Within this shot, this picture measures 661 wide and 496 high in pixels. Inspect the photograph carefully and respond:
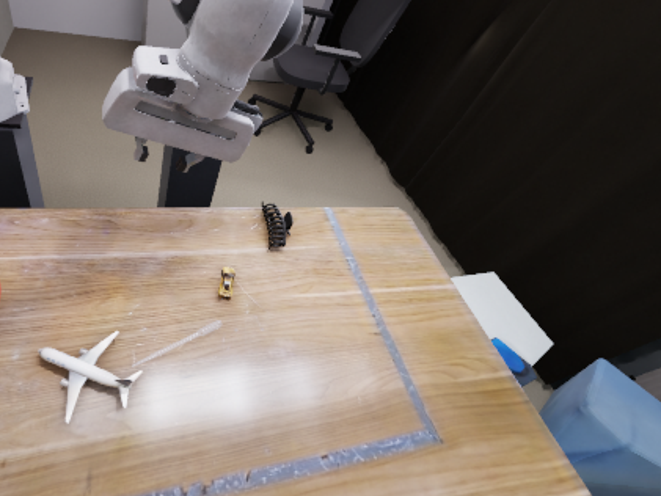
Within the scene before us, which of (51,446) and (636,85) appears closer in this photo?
(51,446)

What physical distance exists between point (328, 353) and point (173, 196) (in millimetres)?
630

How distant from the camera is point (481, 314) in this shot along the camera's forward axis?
5.787 feet

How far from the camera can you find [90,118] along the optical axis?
73.06 inches

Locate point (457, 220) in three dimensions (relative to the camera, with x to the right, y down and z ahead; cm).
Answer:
(59.7, -18.4, 228.6)

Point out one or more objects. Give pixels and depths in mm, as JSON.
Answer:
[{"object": "blue bin", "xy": [641, 470], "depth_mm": 1604}]

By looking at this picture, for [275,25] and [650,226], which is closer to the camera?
[275,25]

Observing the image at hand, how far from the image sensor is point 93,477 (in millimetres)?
435

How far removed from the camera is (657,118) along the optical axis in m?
1.60

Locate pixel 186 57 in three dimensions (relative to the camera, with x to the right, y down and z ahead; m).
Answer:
(-0.162, -0.212, 0.363)

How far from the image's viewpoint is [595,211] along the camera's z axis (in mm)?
1767

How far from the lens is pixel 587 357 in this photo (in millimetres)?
1904

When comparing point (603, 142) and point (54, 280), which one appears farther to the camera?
point (603, 142)

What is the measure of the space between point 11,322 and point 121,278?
0.555 feet

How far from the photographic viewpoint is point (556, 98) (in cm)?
181.5

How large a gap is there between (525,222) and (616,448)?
859mm

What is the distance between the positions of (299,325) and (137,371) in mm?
277

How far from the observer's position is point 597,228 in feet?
5.88
